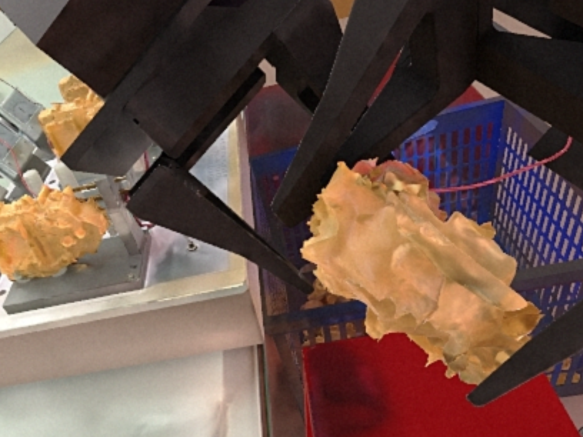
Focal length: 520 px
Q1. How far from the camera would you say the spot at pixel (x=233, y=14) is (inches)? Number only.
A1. 7.2

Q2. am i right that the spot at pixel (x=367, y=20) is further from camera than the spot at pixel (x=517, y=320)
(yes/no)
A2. no

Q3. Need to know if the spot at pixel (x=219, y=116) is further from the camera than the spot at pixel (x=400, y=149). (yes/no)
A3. no

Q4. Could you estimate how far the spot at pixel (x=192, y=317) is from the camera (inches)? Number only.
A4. 15.4

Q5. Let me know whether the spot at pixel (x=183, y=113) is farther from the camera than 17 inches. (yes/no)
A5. no

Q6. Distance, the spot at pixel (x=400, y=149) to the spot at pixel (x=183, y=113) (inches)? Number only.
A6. 50.9

